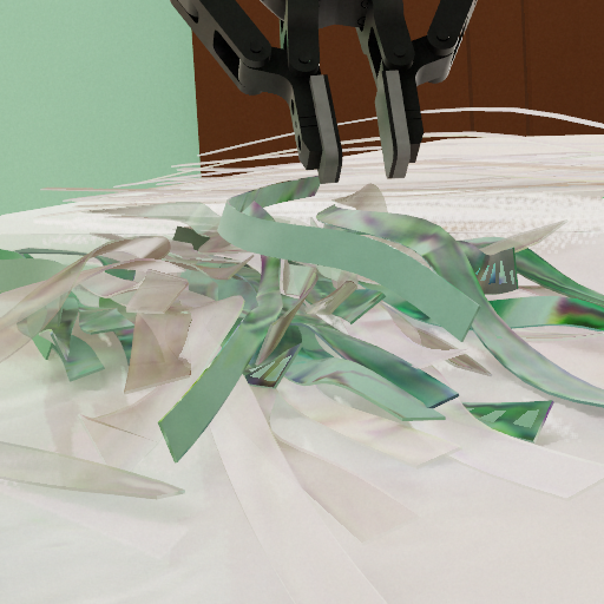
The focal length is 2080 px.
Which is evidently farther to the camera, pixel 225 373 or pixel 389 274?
pixel 389 274

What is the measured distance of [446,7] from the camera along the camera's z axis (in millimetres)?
817

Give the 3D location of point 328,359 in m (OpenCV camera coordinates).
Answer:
(0.006, 0.012, 0.452)

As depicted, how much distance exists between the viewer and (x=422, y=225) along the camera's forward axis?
603 millimetres

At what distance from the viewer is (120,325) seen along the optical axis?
1.683ft

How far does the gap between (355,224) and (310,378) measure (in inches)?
8.60

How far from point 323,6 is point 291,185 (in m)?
0.077

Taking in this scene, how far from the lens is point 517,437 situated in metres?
0.398

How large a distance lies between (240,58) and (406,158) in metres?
0.076

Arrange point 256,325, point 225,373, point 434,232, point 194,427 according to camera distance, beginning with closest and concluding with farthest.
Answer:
1. point 194,427
2. point 225,373
3. point 256,325
4. point 434,232

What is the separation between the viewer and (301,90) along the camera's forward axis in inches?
31.45

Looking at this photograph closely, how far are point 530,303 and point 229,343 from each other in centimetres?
12.5

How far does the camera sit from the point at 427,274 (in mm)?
480

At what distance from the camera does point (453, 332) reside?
46.4 cm

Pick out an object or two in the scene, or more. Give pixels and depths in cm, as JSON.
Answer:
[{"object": "long green strip", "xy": [486, 326], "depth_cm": 50.1}, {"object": "long translucent strip", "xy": [86, 473], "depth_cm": 37.3}]

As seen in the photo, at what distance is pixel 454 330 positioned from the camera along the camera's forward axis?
1.522 ft

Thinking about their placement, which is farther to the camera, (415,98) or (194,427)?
(415,98)

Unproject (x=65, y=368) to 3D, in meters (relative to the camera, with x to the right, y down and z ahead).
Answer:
(-0.059, 0.017, 0.516)
